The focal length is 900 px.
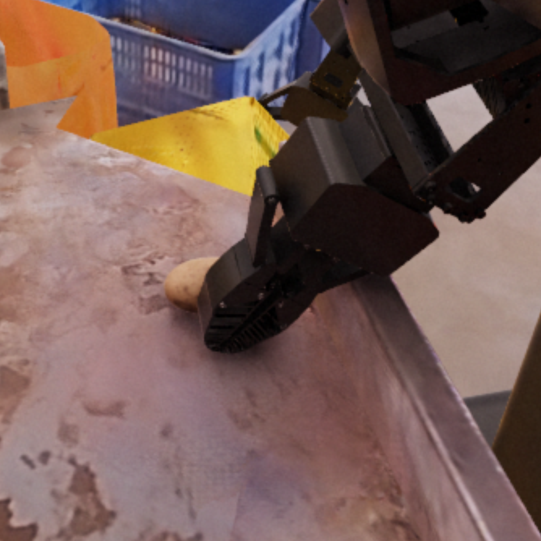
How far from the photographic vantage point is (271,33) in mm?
1758

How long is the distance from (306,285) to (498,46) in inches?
7.41

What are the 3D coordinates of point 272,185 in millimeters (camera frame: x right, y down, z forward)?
(1, -44, 462)

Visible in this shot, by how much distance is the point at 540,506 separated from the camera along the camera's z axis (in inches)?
35.03

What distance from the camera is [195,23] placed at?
203.5cm

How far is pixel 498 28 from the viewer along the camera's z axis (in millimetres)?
385

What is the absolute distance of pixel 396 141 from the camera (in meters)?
0.442

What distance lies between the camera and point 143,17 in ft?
6.820

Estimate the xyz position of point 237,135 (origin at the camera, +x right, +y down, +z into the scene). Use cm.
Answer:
(-3.3, -13.6, 89.4)

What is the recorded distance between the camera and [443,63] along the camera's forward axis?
1.250 ft

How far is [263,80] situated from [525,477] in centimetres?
114.2

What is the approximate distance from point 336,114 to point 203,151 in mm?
164

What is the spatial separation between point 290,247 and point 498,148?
132 mm

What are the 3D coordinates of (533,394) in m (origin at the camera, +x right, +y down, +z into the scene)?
(0.245, 0.113, 0.868)

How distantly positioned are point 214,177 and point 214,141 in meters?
0.045

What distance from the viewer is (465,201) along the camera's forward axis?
43.3 cm

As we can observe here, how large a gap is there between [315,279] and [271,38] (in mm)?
1348

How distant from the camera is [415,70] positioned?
0.370m
